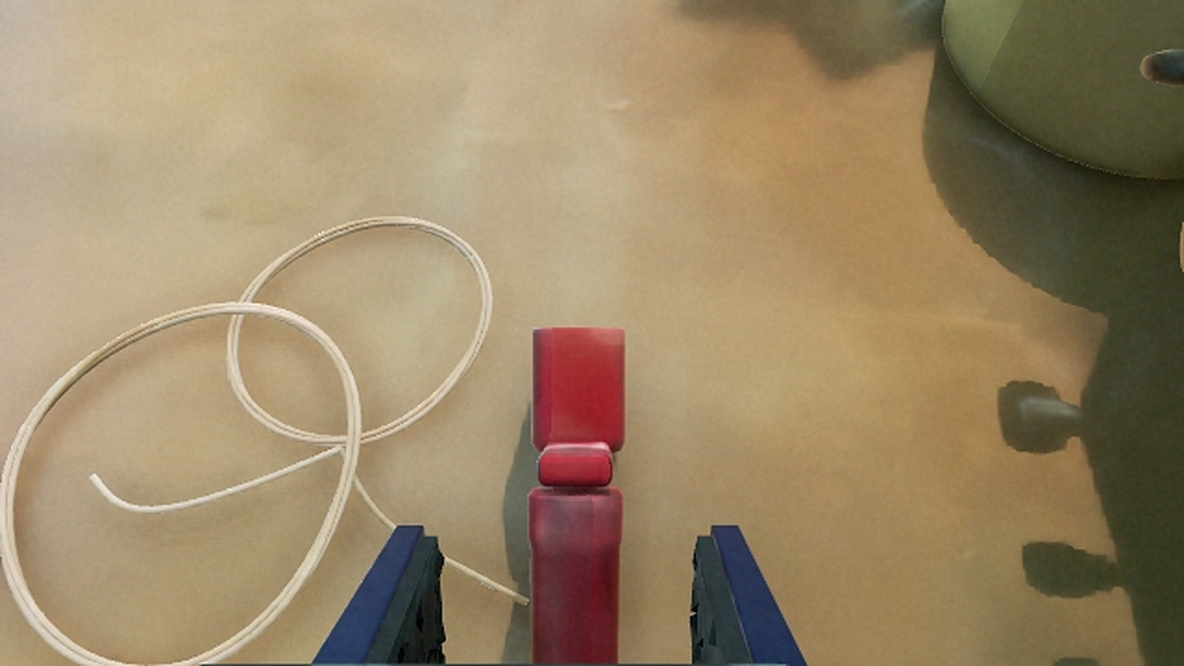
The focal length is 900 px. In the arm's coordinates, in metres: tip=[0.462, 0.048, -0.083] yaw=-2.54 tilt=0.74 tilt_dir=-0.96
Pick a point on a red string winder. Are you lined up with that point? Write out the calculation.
Red string winder: at (574, 600)
Going straight down, the gripper lands at: (571, 643)
Offset right in the picture ≈ 0.000 m
Offset up in the picture ≈ 0.005 m
Picture right, in the arm's axes = (cos(yaw), sin(yaw)) = (cos(-2.54), sin(-2.54)) = (-0.824, -0.566)
Picture up, in the arm's axes = (-sin(yaw), cos(yaw)) = (0.566, -0.824)
Move = offset right × picture right + offset up × picture up = 0.000 × (-0.824, -0.566) + 0.005 × (0.566, -0.824) = (0.003, -0.004) m
Goal = tip + move = (0.462, 0.048) + (0.003, -0.004) = (0.465, 0.044) m
Length of the move = √(0.003² + (-0.004)²) = 0.005 m
Lined up (within 0.02 m)? 0.005 < 0.02, so yes
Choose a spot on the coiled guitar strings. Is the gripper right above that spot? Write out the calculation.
Coiled guitar strings: at (28, 430)
Going straight down, the gripper lands at: (571, 643)
Offset right in the picture ≈ -0.115 m
Offset up in the picture ≈ 0.048 m
Picture right, in the arm's axes = (cos(yaw), sin(yaw)) = (cos(-2.54), sin(-2.54)) = (-0.824, -0.566)
Picture up, in the arm's axes = (-sin(yaw), cos(yaw)) = (0.566, -0.824)
Move = offset right × picture right + offset up × picture up = -0.115 × (-0.824, -0.566) + 0.048 × (0.566, -0.824) = (0.122, 0.026) m
Goal = tip + move = (0.462, 0.048) + (0.122, 0.026) = (0.584, 0.074) m
Length of the move = √(0.122² + 0.026²) = 0.125 m
Lined up (within 0.02 m)? 0.125 ≥ 0.02, so no
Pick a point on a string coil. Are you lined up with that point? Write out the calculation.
String coil: at (419, 415)
Going straight down, the gripper lands at: (571, 643)
Offset right in the picture ≈ -0.034 m
Offset up in the picture ≈ 0.053 m
Picture right, in the arm's axes = (cos(yaw), sin(yaw)) = (cos(-2.54), sin(-2.54)) = (-0.824, -0.566)
Picture up, in the arm's axes = (-sin(yaw), cos(yaw)) = (0.566, -0.824)
Move = offset right × picture right + offset up × picture up = -0.034 × (-0.824, -0.566) + 0.053 × (0.566, -0.824) = (0.058, -0.024) m
Goal = tip + move = (0.462, 0.048) + (0.058, -0.024) = (0.520, 0.024) m
Length of the move = √(0.058² + (-0.024)²) = 0.063 m
Lined up (within 0.02 m)? 0.063 ≥ 0.02, so no
